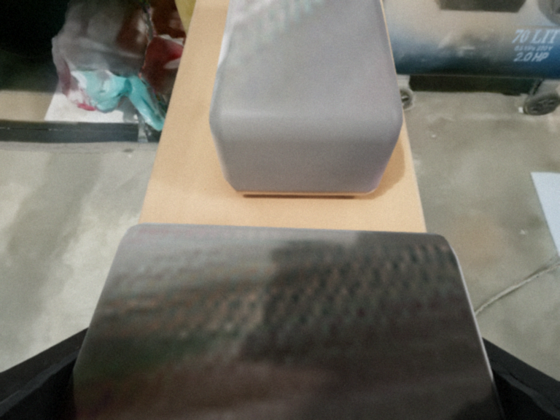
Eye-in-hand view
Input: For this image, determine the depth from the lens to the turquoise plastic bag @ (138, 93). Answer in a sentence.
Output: It's about 86.2 cm away.
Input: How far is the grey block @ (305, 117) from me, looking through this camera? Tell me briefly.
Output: 10.7 cm.
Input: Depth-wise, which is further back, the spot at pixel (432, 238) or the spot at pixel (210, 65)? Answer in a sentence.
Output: The spot at pixel (210, 65) is further away.
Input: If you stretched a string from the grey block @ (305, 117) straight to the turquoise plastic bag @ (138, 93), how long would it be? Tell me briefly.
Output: Straight line: 90.2 cm.
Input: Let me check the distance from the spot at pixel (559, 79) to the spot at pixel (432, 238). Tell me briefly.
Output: Just about 159.5 cm.
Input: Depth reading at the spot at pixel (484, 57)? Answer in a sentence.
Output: I'd say 105.2 cm.
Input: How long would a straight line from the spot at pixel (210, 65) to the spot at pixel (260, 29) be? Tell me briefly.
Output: roughly 7.5 cm
